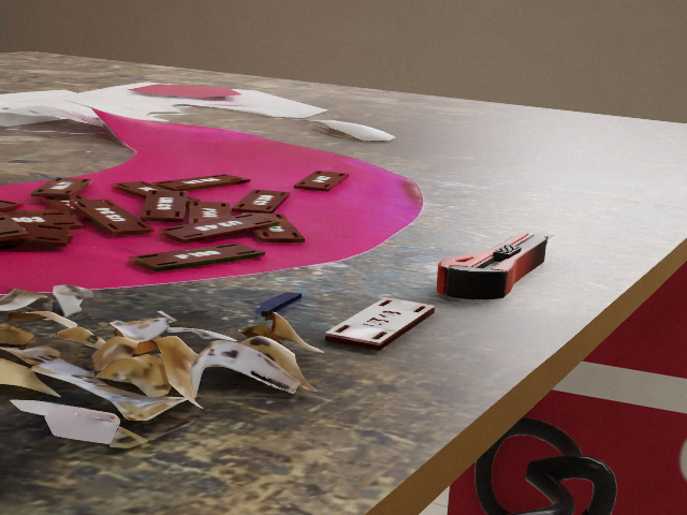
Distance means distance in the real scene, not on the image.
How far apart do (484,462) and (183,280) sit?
106.4 centimetres

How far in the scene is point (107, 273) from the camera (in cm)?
71.3

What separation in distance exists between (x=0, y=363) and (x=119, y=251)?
0.781 ft

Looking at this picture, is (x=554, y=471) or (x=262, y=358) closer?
(x=262, y=358)

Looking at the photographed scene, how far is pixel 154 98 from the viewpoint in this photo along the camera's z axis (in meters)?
1.528

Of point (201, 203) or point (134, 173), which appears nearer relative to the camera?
point (201, 203)

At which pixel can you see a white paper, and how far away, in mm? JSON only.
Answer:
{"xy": [45, 111], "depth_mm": 1219}

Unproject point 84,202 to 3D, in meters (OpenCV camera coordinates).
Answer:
(-0.177, -0.038, 0.864)

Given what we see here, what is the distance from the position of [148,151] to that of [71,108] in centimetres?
27.8

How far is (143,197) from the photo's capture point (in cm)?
92.6

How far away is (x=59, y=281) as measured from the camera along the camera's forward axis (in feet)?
2.259

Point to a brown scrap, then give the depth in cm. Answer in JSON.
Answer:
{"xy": [150, 366], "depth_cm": 51.3}

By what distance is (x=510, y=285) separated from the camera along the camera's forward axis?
0.725m

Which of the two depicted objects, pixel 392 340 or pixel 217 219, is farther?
pixel 217 219

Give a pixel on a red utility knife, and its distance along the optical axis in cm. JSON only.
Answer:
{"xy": [511, 265], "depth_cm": 72.7}

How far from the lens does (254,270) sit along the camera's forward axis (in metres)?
0.740

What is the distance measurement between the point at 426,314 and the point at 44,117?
756 mm

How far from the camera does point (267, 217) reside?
0.875 meters

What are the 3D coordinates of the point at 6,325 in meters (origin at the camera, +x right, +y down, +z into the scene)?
(-0.156, 0.032, 0.588)

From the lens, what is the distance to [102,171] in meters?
1.032
